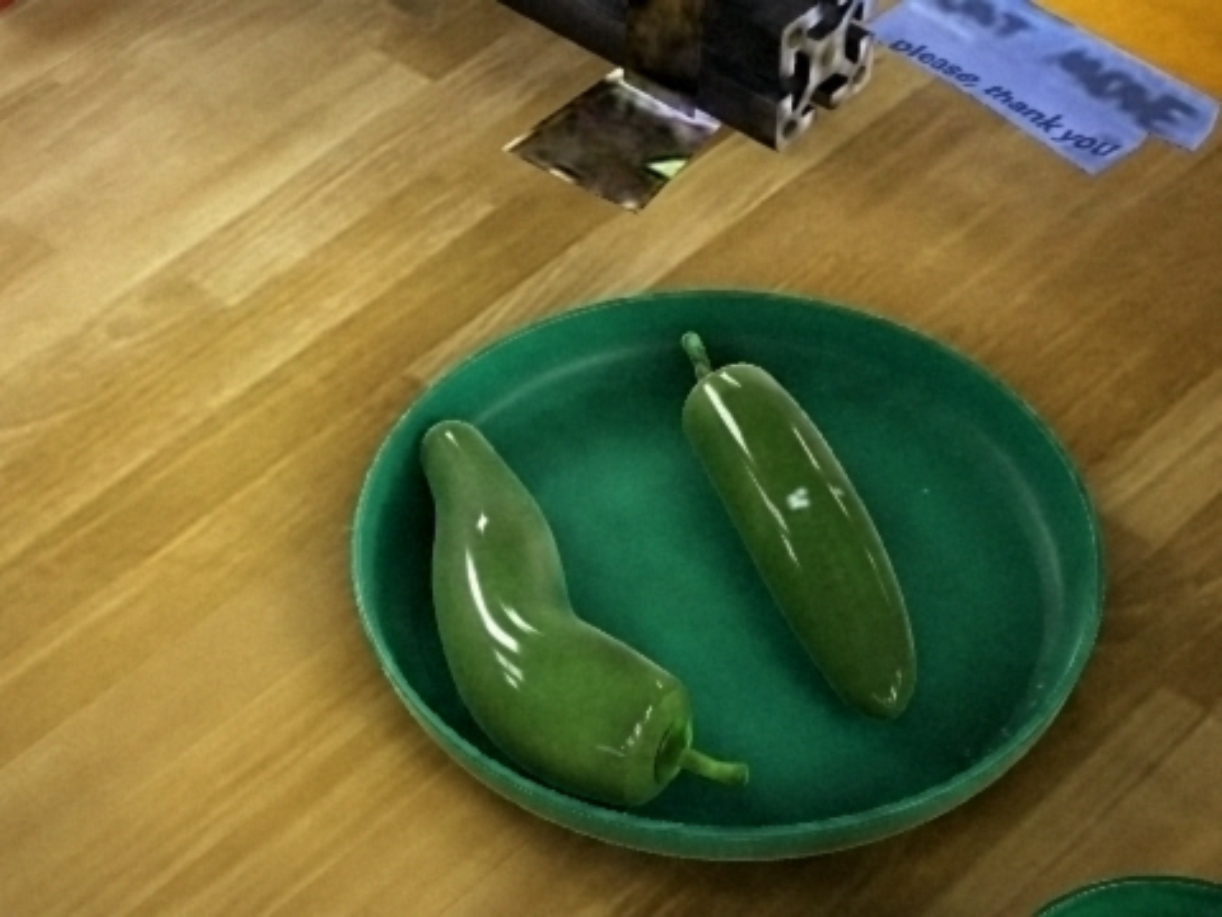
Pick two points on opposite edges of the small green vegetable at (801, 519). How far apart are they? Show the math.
Physical size ≈ 3.0 cm
Opposite edges: (746, 549), (854, 491)
Apparent size = √((854 − 746)² + (549 − 491)²) = 123 px
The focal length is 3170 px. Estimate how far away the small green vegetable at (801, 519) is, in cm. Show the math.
Depth = focal length × physical size / apparent size = 3170 × 3.0 / 123 = 77.3 cm
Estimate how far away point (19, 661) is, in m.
0.79
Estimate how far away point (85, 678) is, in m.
0.79
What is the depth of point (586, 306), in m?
0.84
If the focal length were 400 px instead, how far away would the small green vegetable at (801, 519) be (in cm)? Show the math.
Depth = focal length × physical size / apparent size = 400 × 3.0 / 123 = 9.8 cm
